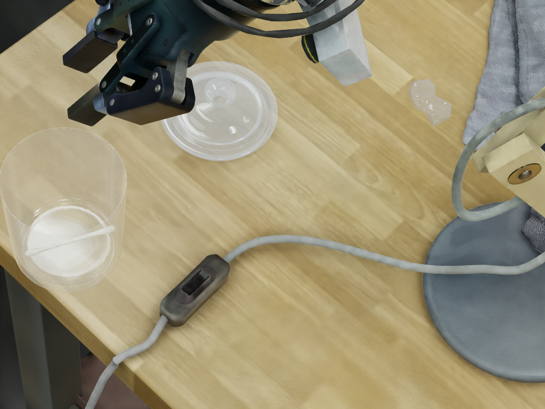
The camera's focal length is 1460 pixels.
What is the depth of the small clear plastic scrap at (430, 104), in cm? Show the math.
Real size ≈ 4.3 cm
Endpoints: (411, 82), (445, 120)
Size in the image = √((445 − 411)² + (120 − 82)²) = 51 px
Depth = focal length × real size ÷ size in the image = 1460 × 4.3 ÷ 51 = 123.1 cm
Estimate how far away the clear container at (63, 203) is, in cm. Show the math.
Real size ≈ 12.0 cm
Endpoints: (63, 127), (63, 292)
Size in the image = 292 − 127 = 165 px
Depth = focal length × real size ÷ size in the image = 1460 × 12.0 ÷ 165 = 106.2 cm
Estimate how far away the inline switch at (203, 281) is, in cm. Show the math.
Real size ≈ 6.3 cm
Endpoints: (166, 318), (225, 260)
Size in the image = √((225 − 166)² + (318 − 260)²) = 83 px
Depth = focal length × real size ÷ size in the image = 1460 × 6.3 ÷ 83 = 110.8 cm
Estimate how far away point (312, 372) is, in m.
1.049
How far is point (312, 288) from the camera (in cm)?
108.4
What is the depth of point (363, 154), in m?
1.148
